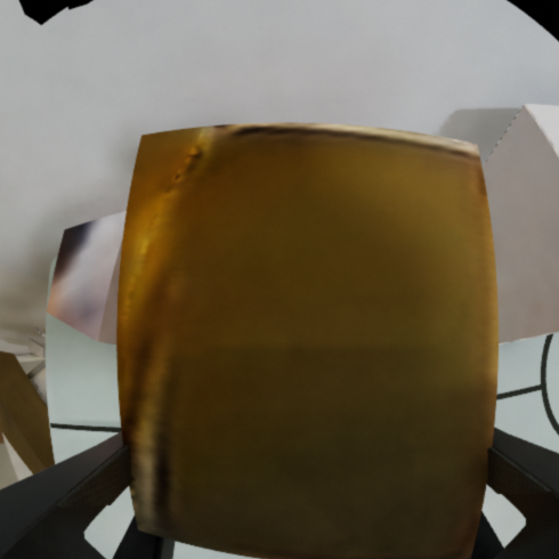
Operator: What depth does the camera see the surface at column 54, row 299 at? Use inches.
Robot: The camera is 7.4in from the surface at column 54, row 299.
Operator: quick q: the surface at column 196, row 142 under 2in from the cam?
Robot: no
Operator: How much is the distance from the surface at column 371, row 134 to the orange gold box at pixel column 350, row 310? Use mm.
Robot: I'd say 52mm.
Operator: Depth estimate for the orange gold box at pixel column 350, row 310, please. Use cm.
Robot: It's roughly 6.8cm from the lens.
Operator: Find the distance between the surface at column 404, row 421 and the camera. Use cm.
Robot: Roughly 5.8cm.
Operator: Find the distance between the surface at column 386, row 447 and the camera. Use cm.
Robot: About 5.7cm from the camera.
